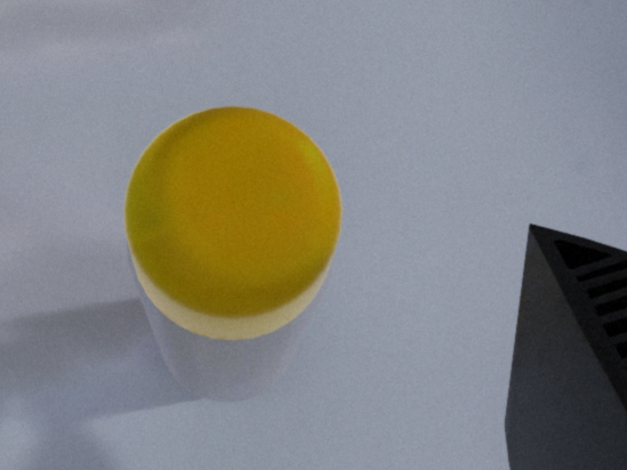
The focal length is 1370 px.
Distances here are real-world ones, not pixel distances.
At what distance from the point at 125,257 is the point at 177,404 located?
25 mm

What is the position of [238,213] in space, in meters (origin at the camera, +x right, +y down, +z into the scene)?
(-0.007, -0.002, 0.126)

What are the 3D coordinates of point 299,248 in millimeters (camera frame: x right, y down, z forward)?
(-1, 1, 126)

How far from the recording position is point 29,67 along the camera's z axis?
0.745 ft

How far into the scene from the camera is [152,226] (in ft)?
0.411

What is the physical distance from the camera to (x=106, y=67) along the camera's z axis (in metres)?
0.228

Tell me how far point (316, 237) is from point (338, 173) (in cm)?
10.1

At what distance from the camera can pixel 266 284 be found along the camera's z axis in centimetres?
12.5

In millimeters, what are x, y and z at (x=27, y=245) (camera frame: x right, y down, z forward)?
(-47, 2, 221)

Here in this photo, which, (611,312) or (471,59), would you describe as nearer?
(611,312)

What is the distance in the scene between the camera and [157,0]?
0.757 feet

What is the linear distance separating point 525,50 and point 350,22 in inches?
1.17

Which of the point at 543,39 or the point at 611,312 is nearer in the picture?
the point at 611,312

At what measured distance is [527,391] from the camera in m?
0.129

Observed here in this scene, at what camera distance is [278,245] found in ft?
0.412

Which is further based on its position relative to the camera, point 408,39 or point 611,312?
point 408,39

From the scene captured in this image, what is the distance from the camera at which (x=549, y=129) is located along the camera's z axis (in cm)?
23.1

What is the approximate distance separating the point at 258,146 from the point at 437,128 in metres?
0.106

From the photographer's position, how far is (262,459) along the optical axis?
0.217 m

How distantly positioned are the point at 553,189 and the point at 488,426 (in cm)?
4.0
